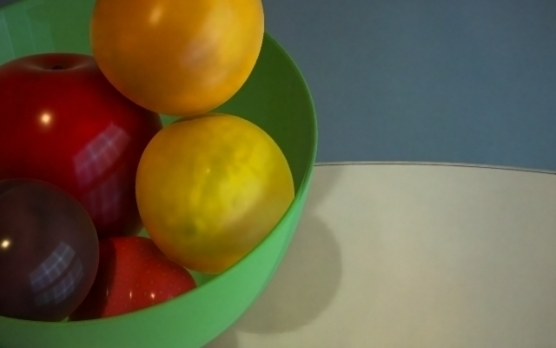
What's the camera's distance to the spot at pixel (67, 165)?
419 millimetres
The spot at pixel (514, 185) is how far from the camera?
506 millimetres
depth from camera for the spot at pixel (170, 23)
399 millimetres
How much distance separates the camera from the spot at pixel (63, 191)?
401 millimetres
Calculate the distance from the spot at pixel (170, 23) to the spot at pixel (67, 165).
62 millimetres
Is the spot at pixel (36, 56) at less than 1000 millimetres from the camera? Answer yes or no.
yes
